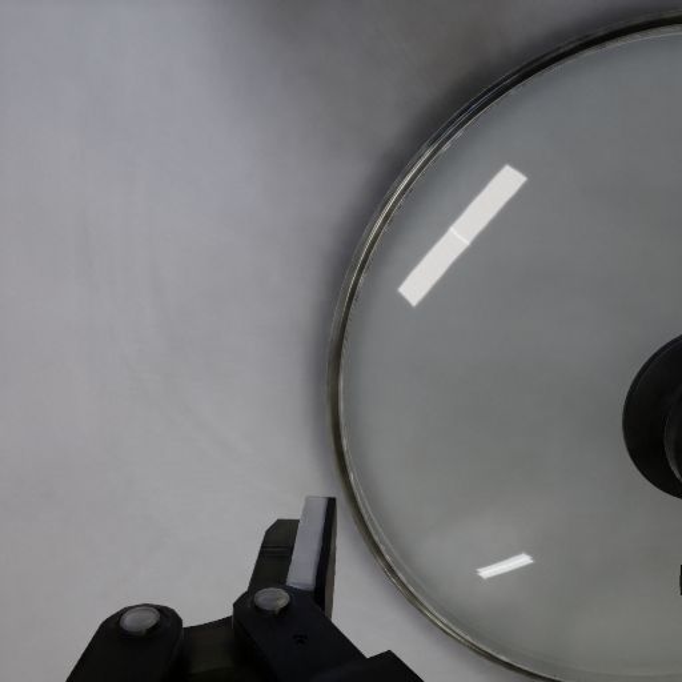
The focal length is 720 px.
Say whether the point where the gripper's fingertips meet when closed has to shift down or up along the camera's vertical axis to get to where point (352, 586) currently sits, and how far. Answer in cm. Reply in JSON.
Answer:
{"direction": "down", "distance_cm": 5.5}

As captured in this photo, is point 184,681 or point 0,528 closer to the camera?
point 184,681

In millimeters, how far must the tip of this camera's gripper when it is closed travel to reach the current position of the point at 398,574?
114

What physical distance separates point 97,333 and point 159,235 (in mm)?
42

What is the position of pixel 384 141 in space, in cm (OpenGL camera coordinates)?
(1.4, 6.6, -24.1)

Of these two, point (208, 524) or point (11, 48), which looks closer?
point (11, 48)

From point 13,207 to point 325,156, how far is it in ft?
0.351

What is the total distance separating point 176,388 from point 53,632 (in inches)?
4.48

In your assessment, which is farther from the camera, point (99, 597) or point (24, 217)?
point (99, 597)

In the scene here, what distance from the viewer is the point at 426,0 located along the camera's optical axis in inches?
9.07

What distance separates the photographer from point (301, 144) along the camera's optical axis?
241mm

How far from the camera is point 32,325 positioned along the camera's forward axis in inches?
10.03

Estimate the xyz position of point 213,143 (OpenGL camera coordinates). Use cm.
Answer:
(-4.2, 6.6, -24.0)

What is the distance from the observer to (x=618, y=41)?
0.222 meters

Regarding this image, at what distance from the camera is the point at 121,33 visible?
0.761ft

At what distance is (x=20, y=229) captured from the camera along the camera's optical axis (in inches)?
9.71

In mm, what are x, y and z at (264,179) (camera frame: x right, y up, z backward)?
(-26, 54, -243)

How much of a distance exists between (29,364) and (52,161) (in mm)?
72

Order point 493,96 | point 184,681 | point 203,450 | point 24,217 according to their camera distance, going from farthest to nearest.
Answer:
point 203,450 > point 24,217 > point 493,96 > point 184,681

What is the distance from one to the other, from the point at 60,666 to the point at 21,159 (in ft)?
0.644

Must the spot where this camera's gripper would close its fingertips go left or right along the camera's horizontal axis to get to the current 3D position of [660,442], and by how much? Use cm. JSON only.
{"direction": "right", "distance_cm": 6.4}

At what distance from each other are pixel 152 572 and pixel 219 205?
0.142 metres

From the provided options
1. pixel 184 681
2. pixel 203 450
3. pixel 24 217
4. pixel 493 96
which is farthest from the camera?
pixel 203 450

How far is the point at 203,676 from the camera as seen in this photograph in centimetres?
10.1

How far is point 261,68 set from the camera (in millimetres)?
235

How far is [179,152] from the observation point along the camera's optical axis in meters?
0.241

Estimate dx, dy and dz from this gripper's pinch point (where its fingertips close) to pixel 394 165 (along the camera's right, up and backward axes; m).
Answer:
(-0.017, 0.100, -0.081)
